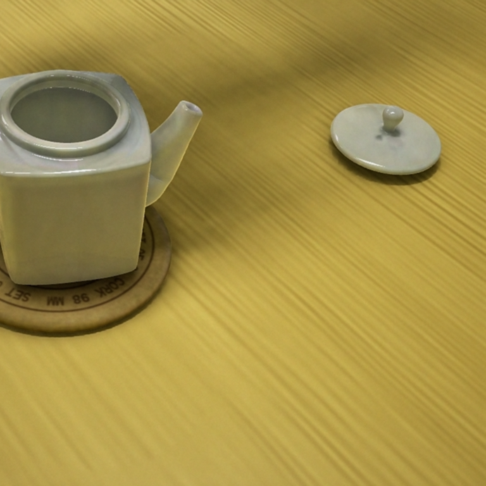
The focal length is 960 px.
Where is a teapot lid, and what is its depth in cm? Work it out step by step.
Location: (366, 132)
Edge pixels: (331, 132), (440, 146)
Size in pixels = sqrt((440 - 331)^2 + (146 - 132)^2) = 110 px
Actual size ≈ 5.5 cm
Distance = focal length * actual size / size in pixels = 960 * 5.5 / 110 = 48.0 cm
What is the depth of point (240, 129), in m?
0.489
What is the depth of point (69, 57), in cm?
52.3
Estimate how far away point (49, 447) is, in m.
0.343
